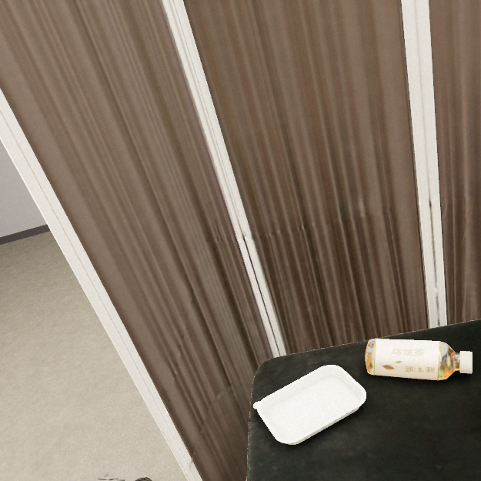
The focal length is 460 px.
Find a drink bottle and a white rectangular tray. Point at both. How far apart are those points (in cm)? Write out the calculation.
Drink bottle: pixel (419, 359), depth ≈ 83.8 cm
White rectangular tray: pixel (304, 419), depth ≈ 87.1 cm
Gap in the image plane ≈ 23.6 cm
Depth gap = 87.1 - 83.8 = 3.3 cm
Total distance = √(gap in the image plane² + depth gap²) = √(23.6² + 3.3²) = 23.8 cm
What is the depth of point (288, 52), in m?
1.08
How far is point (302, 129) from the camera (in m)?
1.18
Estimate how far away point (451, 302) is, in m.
1.48
